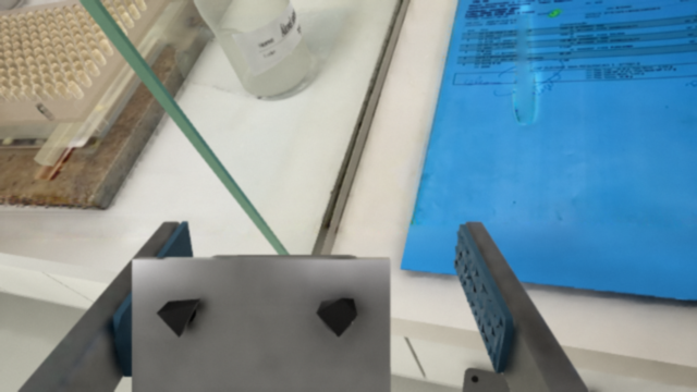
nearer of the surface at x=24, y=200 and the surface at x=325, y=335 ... The surface at x=325, y=335.
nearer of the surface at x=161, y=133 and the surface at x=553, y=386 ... The surface at x=553, y=386.
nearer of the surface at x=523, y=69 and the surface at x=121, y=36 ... The surface at x=121, y=36.
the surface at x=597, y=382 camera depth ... 29.8 inches.
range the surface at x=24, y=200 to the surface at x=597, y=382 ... 32.9 inches.
